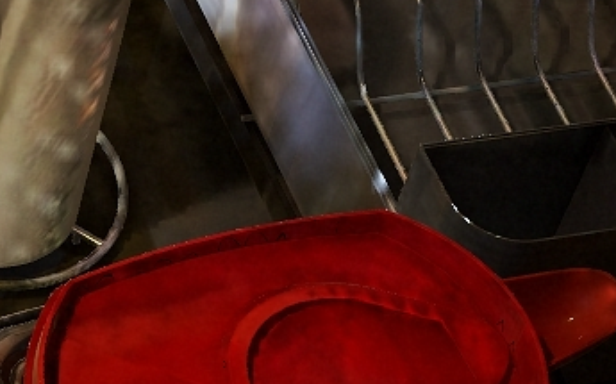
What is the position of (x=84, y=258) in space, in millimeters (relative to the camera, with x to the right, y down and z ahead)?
(-100, 30, 1222)

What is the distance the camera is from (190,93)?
1.305 meters

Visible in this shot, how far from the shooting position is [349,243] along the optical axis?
3.283ft

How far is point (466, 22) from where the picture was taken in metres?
1.344

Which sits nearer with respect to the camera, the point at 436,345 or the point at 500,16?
the point at 436,345

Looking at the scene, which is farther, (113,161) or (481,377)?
(113,161)

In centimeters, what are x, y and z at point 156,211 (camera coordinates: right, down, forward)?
(-7.0, 0.9, 125.1)

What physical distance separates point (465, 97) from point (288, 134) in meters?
0.145

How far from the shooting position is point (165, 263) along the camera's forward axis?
0.972 m

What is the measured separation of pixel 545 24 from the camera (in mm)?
1357

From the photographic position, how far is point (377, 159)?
1268mm

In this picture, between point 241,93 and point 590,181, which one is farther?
point 241,93

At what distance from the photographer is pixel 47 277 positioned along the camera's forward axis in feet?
3.926

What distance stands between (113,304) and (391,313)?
0.342 feet

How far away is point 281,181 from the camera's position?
4.081 feet

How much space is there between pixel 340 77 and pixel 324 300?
0.326 metres

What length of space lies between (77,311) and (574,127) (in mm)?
255
